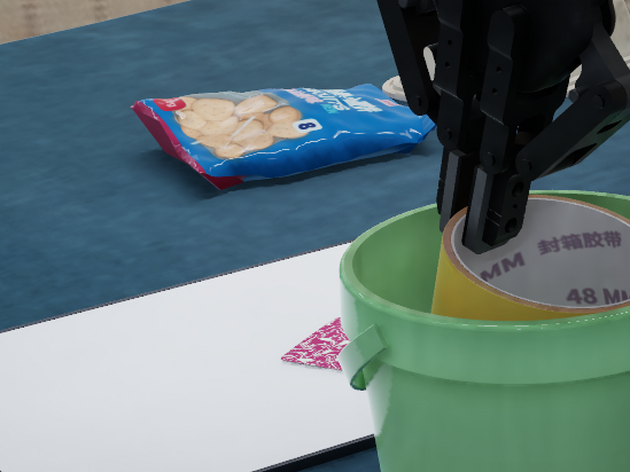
Could you estimate how far pixel (119, 393) is from the camera?
[1] 14 inches
[2] 23 inches
[3] 40 inches
-> [3] 40 inches
Could you estimate how far the blue snack bag @ (241, 125) is from the camera?
[1] 92 inches
[2] 282 inches
[3] 161 inches
[4] 52 inches
-> [4] 52 inches
Could you estimate how far the white board @ (53, 399) is from the camera?
[1] 40 inches
[2] 63 inches
-> [1] 40 inches
